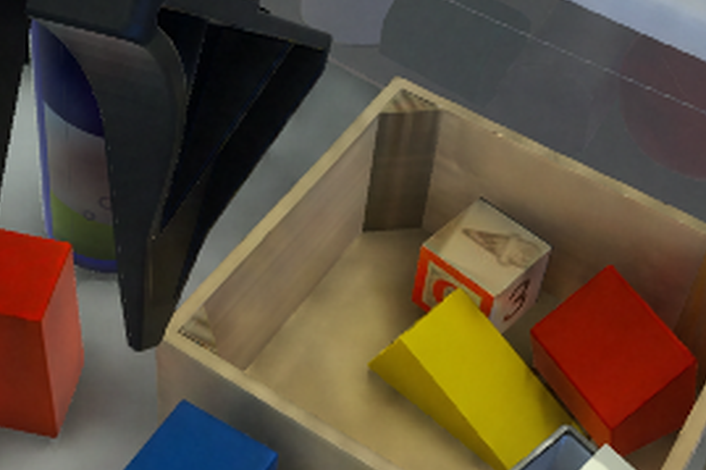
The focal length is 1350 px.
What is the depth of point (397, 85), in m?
0.441
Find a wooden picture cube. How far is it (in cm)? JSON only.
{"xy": [505, 295], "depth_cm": 42.0}
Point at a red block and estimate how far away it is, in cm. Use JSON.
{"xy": [3, 342], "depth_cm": 37.8}
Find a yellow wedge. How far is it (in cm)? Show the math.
Location: (497, 395)
Edge pixels: (444, 427), (521, 362)
Apparent size = sqrt((521 - 444)^2 + (427 - 362)^2) = 101 px
Physical size ≈ 3.1 cm
Depth = focal length * physical size / apparent size = 1350 * 3.1 / 101 = 41.4 cm
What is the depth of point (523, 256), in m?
0.426
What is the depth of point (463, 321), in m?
0.417
